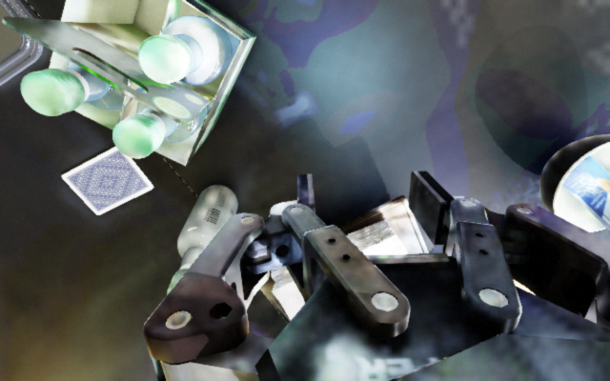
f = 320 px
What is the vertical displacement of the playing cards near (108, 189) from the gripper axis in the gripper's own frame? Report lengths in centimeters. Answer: 9.2 cm down
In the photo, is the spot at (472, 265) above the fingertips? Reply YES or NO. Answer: NO
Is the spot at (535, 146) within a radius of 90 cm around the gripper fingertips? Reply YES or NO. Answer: YES
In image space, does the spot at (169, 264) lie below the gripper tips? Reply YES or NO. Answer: YES
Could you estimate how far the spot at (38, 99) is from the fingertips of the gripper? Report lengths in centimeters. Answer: 19.2 cm
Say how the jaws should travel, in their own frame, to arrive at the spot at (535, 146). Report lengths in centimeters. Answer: 25.9 cm right, 4.5 cm down, 22.1 cm forward
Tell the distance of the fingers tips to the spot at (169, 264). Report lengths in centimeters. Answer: 37.1 cm
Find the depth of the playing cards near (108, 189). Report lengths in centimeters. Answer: 39.4 cm
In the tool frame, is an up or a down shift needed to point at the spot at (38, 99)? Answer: up
